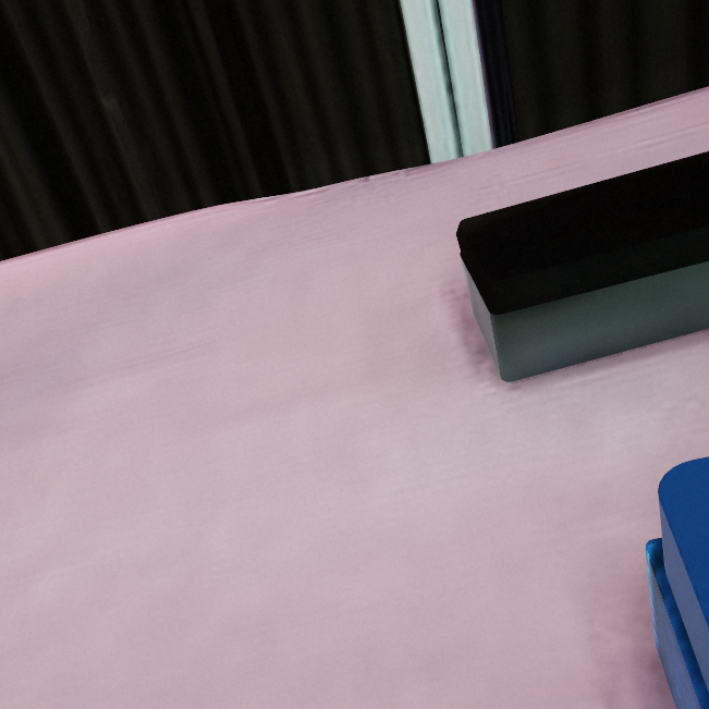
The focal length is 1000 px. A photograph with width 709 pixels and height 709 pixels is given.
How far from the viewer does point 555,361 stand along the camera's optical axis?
323 millimetres

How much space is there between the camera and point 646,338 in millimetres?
322

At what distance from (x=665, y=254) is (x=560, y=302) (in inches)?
1.34

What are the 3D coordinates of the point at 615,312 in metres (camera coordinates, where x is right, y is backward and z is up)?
(0.082, -0.316, 0.013)

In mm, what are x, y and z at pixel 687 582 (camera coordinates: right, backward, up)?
(60, -181, -41)

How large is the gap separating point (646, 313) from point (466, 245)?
0.061 metres

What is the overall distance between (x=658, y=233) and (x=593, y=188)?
1.33 inches

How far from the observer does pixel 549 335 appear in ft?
1.044

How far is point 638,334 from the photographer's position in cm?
32.1

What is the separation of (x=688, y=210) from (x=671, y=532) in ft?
0.491

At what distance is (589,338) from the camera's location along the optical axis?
0.320 m

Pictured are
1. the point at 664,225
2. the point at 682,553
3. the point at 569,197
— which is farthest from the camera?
the point at 569,197

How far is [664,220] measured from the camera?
0.308 metres

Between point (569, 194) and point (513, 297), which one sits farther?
point (569, 194)

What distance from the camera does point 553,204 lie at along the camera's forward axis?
0.329m

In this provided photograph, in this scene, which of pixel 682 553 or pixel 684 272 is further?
pixel 684 272

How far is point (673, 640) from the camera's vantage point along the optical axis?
201 millimetres
